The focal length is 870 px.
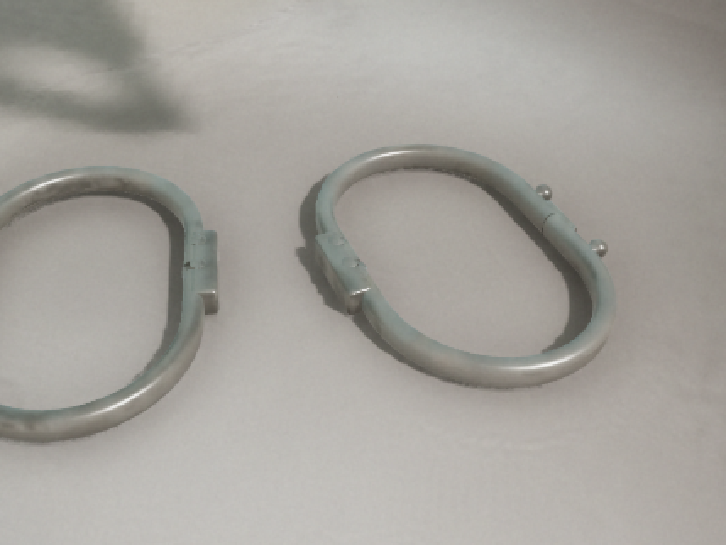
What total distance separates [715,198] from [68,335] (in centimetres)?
11.7

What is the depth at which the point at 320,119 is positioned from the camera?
18.3 centimetres

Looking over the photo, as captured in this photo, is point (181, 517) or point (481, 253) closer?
point (181, 517)

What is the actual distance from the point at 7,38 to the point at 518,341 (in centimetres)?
14.7

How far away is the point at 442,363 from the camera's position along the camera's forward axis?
0.123 meters

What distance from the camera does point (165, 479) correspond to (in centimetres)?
11.1

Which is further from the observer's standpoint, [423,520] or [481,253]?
[481,253]

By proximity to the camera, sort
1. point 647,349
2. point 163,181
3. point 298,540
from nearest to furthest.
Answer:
1. point 298,540
2. point 647,349
3. point 163,181

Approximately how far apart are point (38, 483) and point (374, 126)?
102mm

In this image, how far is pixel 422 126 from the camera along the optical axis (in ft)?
0.593

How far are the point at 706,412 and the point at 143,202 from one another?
10.1 cm

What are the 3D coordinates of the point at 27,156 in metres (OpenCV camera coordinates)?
(-0.066, -0.023, 0.169)

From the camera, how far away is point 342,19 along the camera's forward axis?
223 millimetres

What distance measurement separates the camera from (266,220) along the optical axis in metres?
0.154

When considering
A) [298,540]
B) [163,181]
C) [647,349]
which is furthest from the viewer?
[163,181]

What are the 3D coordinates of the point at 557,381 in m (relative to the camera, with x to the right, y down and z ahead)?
(0.028, 0.016, 0.126)

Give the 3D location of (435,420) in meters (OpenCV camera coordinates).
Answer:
(0.010, 0.020, 0.120)

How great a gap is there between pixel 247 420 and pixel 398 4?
0.146 metres

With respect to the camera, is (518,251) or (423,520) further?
(518,251)

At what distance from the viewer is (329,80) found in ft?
0.647

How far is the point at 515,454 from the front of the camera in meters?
0.116

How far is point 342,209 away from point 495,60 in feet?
0.230

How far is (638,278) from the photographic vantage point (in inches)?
5.68
